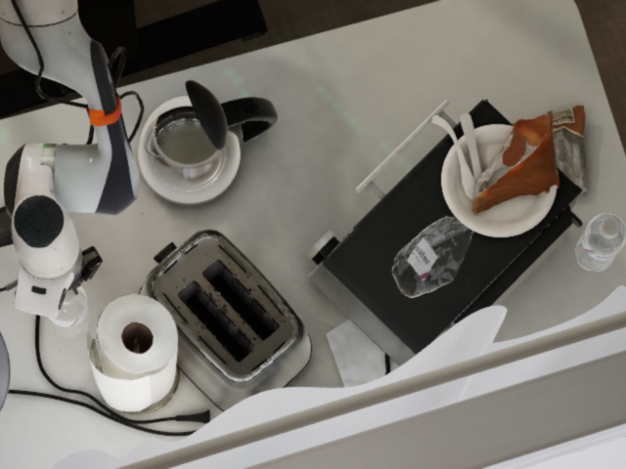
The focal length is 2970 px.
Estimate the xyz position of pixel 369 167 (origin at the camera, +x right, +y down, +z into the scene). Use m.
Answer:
(0.088, -0.105, 4.658)

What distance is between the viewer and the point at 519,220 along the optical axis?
443.4 cm

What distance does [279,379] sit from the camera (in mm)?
4492

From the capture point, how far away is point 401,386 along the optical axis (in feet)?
9.731

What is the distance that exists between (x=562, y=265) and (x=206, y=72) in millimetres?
635

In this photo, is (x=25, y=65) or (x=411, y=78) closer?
(x=25, y=65)

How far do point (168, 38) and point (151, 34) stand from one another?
0.107 feet

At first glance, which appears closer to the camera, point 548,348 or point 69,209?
point 548,348

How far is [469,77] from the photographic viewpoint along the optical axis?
4696mm

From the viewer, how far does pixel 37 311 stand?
13.763 ft

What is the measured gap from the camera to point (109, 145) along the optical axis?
161.83 inches

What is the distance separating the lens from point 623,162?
4.675m

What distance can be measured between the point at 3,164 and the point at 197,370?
46.7 centimetres

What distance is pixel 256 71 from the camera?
4.684m

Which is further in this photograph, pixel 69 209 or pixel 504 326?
pixel 504 326

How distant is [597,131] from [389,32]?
0.363m

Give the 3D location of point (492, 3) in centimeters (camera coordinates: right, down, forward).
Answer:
(28.5, -36.7, 472.4)
